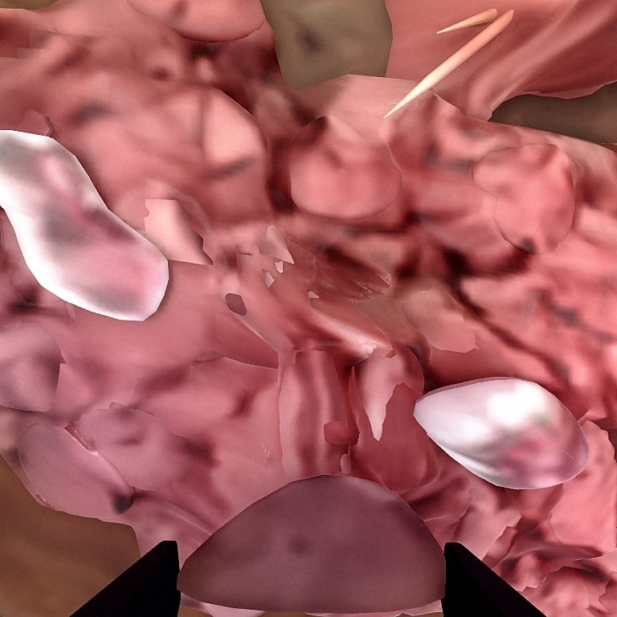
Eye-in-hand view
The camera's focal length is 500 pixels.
depth of the meat scrap at <54, 222>
In m, please. A rough figure will do. Format: JSON Answer: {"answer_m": 0.11}
Figure out whether the meat slice at <320, 520> or the spot at <420, 479> is nearer the camera. Format: JSON Answer: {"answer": "meat slice at <320, 520>"}
Compute the depth of the spot at <275, 562> in camera coordinates. In m, please. A rough figure will do. Format: JSON Answer: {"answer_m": 0.10}
How much farther from the viewer is the spot at <439, 21> than the spot at <394, 536> (m)? A rough figure will do. Format: JSON Answer: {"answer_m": 0.04}
please estimate depth for the spot at <426, 500>
In m, please. A rough figure will do. Format: JSON Answer: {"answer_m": 0.14}
In this image, which is closer: the spot at <49, 267> or the spot at <553, 351>? Format: JSON Answer: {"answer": "spot at <49, 267>"}
